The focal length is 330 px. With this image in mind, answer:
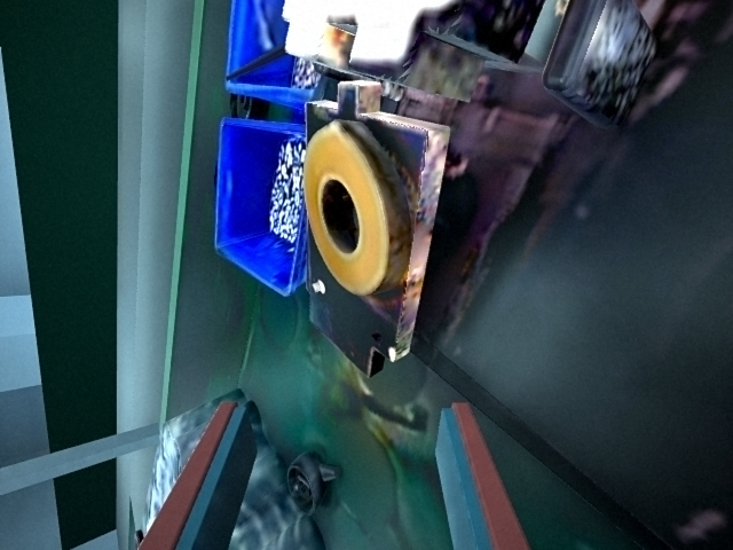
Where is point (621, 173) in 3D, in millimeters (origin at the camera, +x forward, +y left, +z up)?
(115, -88, 35)

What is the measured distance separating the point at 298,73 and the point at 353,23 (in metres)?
0.218

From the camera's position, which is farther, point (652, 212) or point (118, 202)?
point (118, 202)

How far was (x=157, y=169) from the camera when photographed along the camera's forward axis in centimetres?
80.1

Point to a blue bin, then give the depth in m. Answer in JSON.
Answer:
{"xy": [246, 222], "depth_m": 0.333}

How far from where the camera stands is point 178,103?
0.634m

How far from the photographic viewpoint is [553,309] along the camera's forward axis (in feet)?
0.438

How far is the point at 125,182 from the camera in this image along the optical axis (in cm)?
123.8

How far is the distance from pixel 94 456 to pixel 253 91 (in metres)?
1.038

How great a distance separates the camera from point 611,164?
0.117 meters

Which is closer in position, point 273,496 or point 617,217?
point 617,217

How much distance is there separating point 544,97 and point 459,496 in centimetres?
14.2

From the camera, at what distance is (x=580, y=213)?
0.410 feet

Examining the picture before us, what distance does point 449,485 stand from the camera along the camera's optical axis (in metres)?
0.081

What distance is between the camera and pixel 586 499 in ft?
0.457

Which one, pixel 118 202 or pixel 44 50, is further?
pixel 118 202

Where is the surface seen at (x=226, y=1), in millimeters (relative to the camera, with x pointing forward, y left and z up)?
(434, 182, 355)

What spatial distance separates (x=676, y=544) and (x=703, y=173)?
11.9 cm
